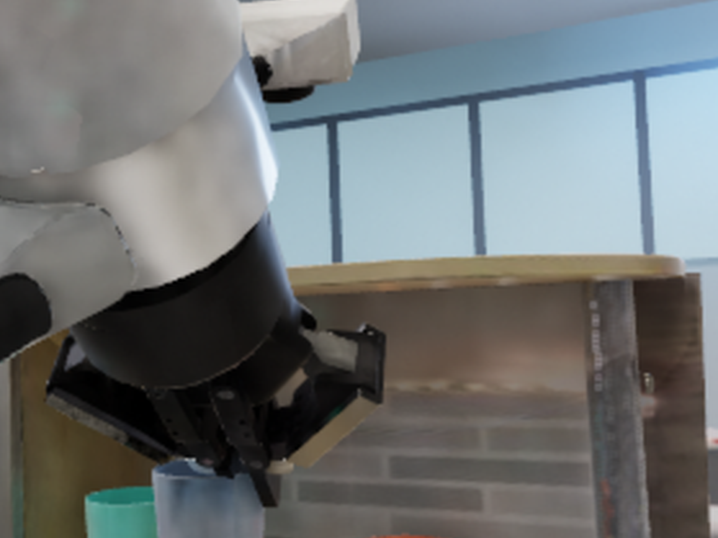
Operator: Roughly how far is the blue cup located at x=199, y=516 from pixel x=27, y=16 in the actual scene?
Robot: Best guess: 24.9 centimetres.
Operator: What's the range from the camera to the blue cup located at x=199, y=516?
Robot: Approximately 38.2 centimetres.
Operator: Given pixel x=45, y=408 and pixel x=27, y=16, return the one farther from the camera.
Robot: Pixel x=45, y=408, by depth.
